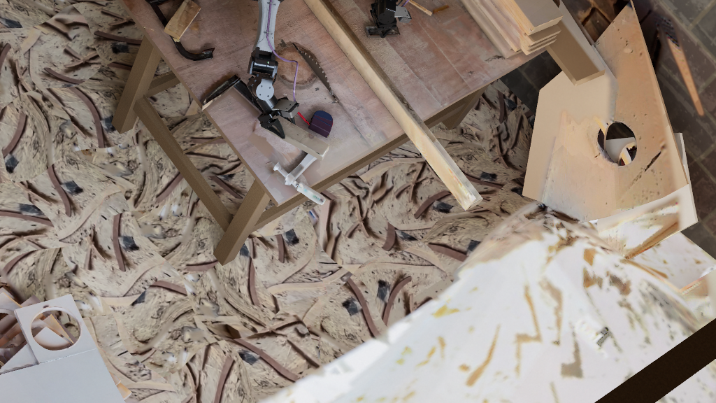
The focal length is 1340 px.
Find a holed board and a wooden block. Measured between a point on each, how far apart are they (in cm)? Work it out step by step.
Holed board: at (80, 345), depth ≈ 427.8 cm
Wooden block: at (187, 9), depth ≈ 446.1 cm
Gap in the image plane ≈ 114.4 cm
Depth gap = 446.1 − 427.8 = 18.3 cm
Total distance = √(gap in the image plane² + depth gap²) = √(114.4² + 18.3²) = 115.9 cm
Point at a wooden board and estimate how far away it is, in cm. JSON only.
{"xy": [491, 33], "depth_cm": 492.5}
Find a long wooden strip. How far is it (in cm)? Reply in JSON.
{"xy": [383, 81], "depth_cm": 454.8}
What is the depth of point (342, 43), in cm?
463.0
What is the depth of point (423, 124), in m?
4.570
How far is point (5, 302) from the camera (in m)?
4.357
